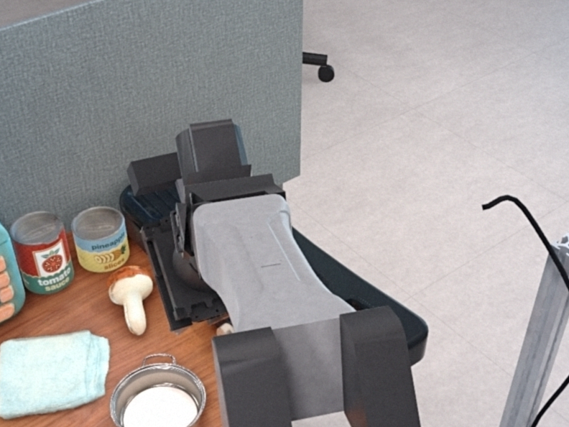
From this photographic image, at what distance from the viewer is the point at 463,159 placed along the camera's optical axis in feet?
7.90

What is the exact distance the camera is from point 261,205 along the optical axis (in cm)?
54.8

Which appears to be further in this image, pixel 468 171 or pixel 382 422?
pixel 468 171

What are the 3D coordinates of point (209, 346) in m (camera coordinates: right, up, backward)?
(-0.088, -0.155, -0.951)

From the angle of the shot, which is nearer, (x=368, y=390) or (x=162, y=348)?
(x=368, y=390)

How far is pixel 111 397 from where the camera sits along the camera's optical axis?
85.6 centimetres

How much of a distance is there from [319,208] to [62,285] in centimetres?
126.8

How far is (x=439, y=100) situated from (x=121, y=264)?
1808 millimetres

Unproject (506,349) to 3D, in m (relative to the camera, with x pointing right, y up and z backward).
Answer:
(0.502, -0.305, -1.841)

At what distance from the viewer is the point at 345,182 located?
7.611 ft

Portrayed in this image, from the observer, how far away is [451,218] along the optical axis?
7.202ft

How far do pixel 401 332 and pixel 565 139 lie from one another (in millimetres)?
2261

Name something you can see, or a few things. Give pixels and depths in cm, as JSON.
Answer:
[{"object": "tomato sauce can", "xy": [42, 262], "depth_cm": 98.4}, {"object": "blue cloth", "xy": [44, 389], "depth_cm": 89.4}, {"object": "mushroom", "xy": [126, 292], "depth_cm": 97.3}, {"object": "silver pot", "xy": [151, 414], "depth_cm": 87.4}]

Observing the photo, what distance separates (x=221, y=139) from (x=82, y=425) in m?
0.39

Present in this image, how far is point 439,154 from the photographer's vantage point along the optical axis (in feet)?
7.95

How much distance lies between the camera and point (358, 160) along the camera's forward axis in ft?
7.88

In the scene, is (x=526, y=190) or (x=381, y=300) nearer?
(x=381, y=300)

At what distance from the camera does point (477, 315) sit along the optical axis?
1.92 m
